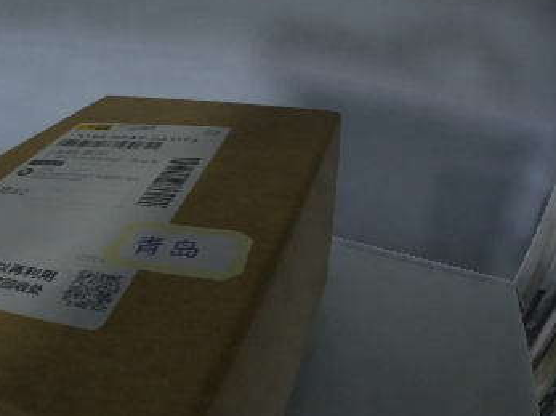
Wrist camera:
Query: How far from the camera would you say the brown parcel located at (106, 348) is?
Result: approx. 3.5in
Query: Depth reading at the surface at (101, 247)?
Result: approx. 4.8in
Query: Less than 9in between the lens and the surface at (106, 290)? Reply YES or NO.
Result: YES
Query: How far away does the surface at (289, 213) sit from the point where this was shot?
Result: approx. 5.5in
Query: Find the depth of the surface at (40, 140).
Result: approx. 7.7in
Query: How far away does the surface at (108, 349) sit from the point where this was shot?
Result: approx. 3.5in
